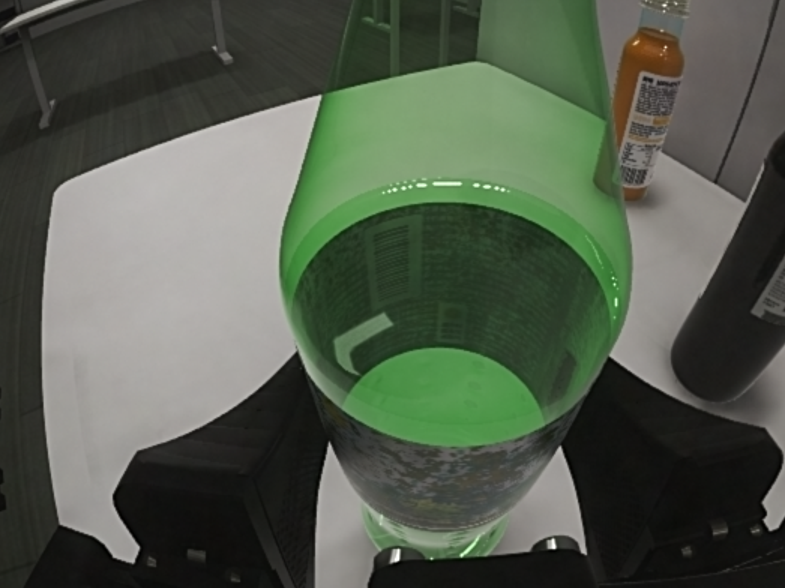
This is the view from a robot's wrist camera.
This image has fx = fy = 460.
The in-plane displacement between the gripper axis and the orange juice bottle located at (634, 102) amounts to 16.3 centimetres right and 6.1 centimetres up.
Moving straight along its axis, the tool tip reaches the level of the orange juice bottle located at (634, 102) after 23.5 centimetres.
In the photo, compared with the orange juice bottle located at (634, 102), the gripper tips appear lower.
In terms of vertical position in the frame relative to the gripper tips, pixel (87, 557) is further down.
